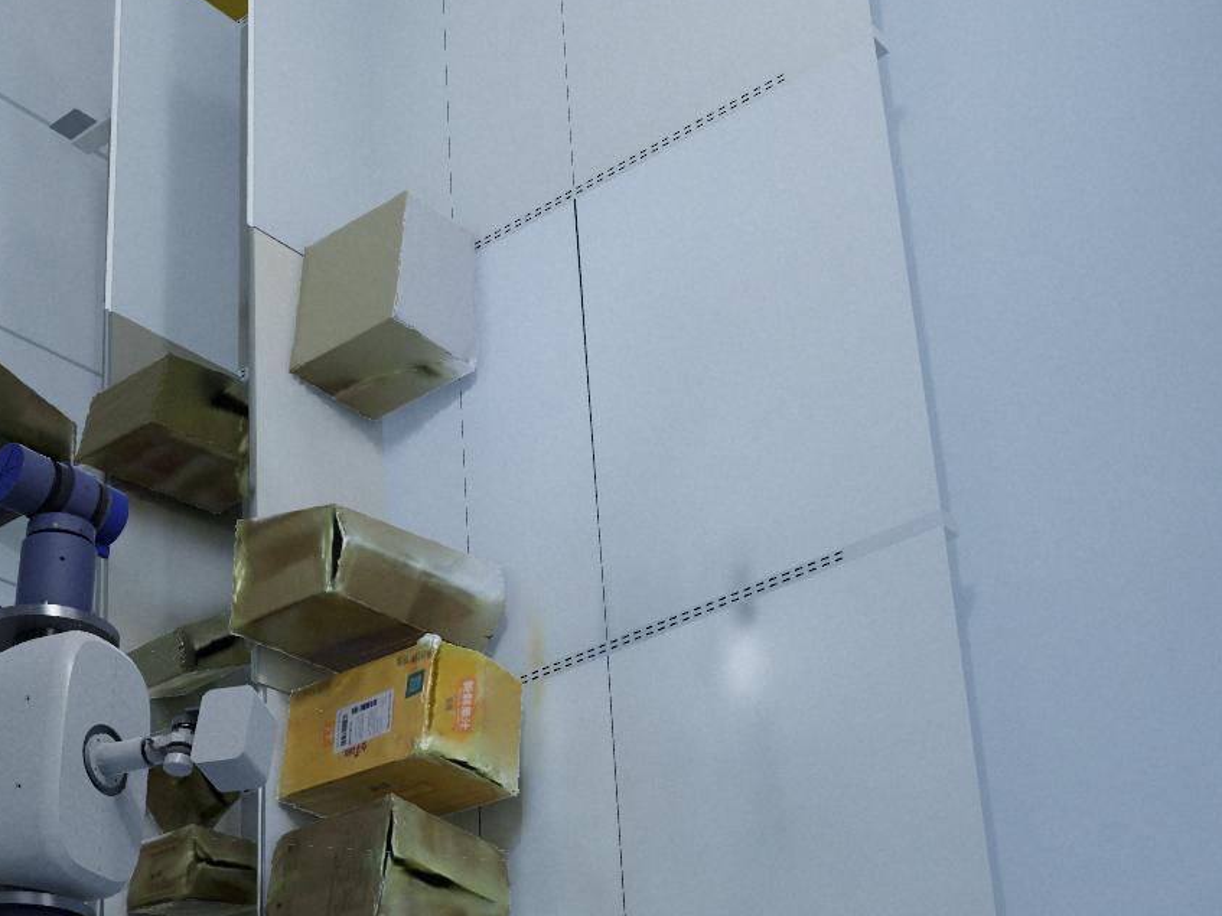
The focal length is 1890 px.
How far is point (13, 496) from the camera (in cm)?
244.8
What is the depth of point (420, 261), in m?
3.377
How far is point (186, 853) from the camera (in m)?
3.250
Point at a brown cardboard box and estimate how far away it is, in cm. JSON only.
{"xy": [345, 897], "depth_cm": 290.4}
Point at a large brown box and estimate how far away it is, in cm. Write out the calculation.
Position in the image: (374, 605)
Edges: (235, 550), (487, 645)
Size in pixels = √((487 - 235)² + (645 - 550)²) = 269 px
True size ≈ 44.0 cm
Distance = focal length × true size / size in pixels = 1890 × 44.0 / 269 = 309.1 cm
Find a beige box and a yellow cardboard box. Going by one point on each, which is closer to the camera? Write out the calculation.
Beige box: at (407, 310), depth ≈ 331.1 cm
Yellow cardboard box: at (468, 717), depth ≈ 299.7 cm
Comparison: 299.7 < 331.1
Closer to the camera: yellow cardboard box
